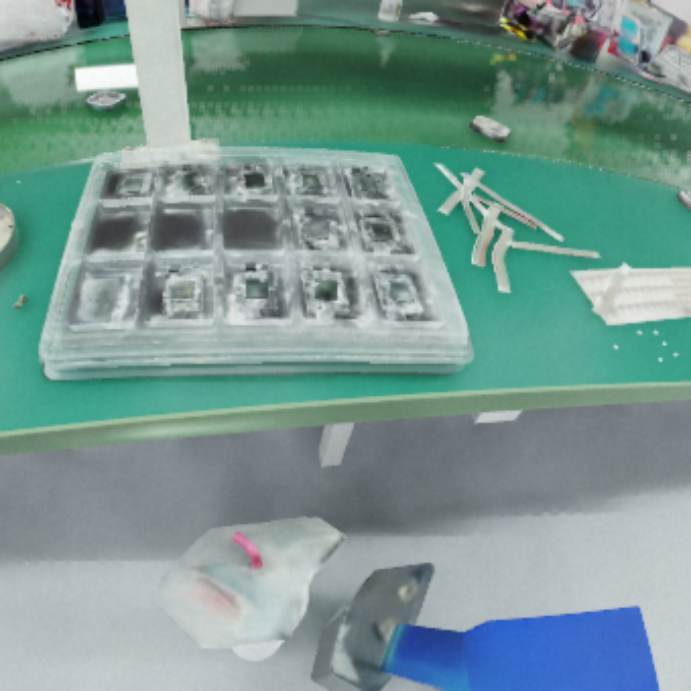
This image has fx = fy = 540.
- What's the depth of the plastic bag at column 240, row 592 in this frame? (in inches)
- Around 20.5 in
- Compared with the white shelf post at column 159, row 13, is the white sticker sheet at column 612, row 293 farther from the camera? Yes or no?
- Yes
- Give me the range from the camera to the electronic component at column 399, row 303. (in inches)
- Around 15.2 in
